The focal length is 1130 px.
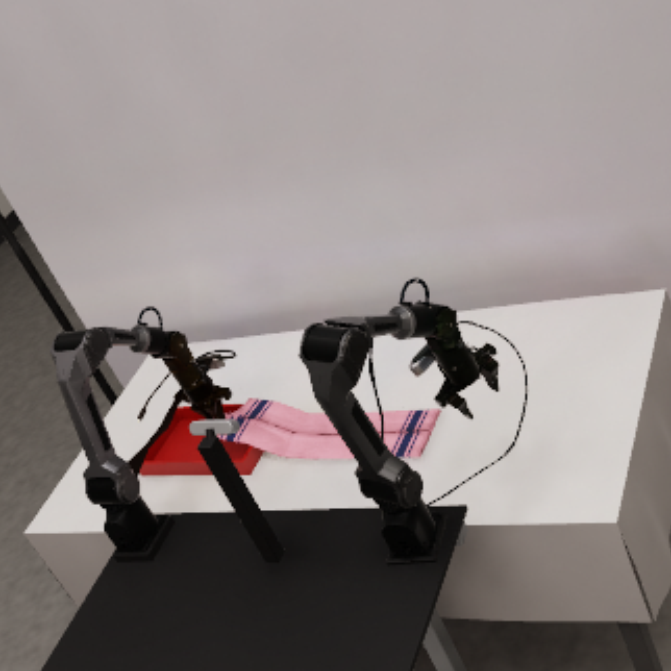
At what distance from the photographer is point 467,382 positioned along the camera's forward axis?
2001 millimetres

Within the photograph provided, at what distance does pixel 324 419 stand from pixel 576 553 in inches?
26.95

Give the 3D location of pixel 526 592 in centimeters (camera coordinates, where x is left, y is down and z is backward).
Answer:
(-35.6, 48.3, -210.9)

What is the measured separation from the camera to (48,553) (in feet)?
8.54

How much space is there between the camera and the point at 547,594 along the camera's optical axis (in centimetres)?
209.4

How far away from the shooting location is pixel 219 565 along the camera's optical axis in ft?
6.90

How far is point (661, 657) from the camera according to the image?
8.389ft

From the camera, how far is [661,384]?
2262 millimetres

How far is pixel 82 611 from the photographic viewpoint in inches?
84.63

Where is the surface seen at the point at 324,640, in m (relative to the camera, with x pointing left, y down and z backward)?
(0.019, 0.503, -1.846)

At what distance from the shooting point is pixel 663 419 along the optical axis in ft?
7.38

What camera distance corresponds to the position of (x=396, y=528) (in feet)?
6.14

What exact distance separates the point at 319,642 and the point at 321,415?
721mm

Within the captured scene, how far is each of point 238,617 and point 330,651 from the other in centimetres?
21.9

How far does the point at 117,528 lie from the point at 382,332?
0.72m

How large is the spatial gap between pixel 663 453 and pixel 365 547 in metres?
0.62

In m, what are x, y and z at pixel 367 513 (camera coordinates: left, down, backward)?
(-0.059, 0.327, -2.060)
